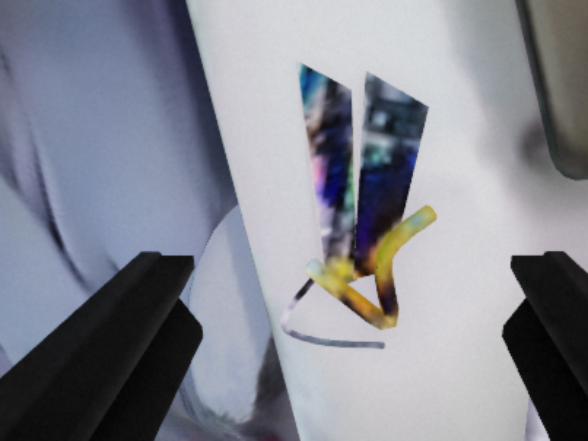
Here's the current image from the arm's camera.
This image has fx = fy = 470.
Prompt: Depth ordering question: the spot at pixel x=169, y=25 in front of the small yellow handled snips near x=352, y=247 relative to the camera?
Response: no

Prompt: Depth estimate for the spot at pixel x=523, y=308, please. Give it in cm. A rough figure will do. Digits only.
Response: 10

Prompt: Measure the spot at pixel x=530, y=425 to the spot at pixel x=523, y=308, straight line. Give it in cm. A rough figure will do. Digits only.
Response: 9

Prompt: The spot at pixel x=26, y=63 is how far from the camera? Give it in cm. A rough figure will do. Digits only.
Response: 28

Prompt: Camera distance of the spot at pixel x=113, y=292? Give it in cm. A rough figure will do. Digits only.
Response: 10

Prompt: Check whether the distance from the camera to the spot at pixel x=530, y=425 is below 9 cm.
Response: no

